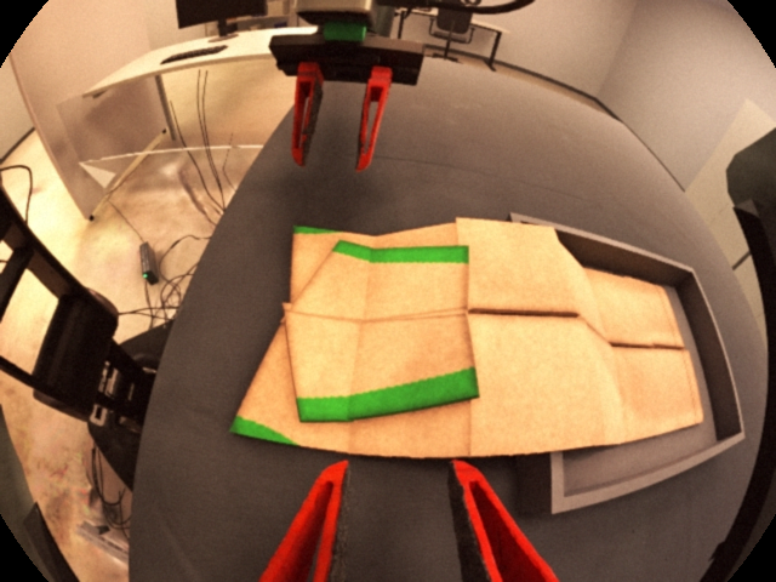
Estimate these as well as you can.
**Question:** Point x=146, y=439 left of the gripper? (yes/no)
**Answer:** Yes

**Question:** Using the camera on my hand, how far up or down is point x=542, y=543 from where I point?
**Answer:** Down by 10.1 centimetres

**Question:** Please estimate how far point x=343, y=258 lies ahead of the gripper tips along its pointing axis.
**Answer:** Approx. 14.1 centimetres

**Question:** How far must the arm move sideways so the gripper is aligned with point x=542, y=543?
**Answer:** Right by 9.4 centimetres

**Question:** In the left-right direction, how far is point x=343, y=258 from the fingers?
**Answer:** Left by 3.5 centimetres

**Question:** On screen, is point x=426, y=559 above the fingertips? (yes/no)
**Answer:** No

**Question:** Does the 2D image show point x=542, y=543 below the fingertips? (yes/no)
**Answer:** Yes

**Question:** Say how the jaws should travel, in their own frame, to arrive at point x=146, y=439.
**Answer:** Left by 15.8 centimetres, then down by 3.9 centimetres, then forward by 4.2 centimetres

